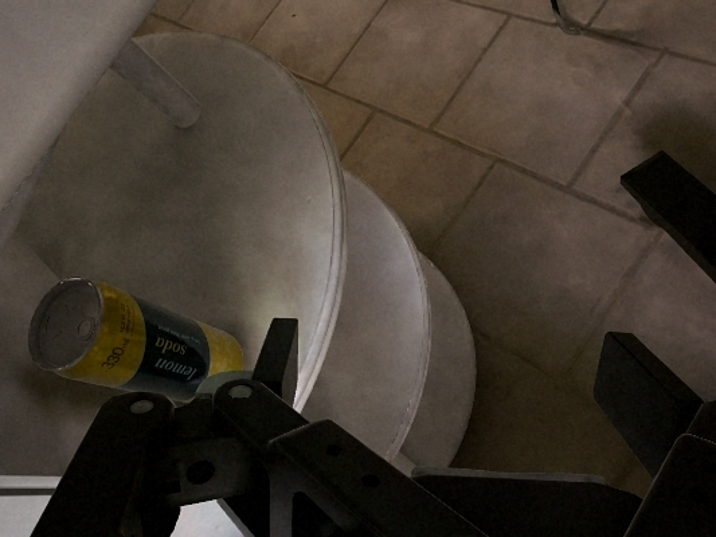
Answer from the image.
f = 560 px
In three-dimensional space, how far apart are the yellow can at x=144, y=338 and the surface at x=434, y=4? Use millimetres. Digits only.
1176
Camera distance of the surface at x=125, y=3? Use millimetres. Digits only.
167
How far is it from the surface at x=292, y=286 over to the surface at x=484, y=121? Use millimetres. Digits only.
810
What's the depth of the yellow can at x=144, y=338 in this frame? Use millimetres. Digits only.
322
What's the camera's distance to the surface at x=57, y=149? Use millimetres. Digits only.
603
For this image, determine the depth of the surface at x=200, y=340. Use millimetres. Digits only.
372
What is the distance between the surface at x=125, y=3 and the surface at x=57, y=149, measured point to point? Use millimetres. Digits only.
509
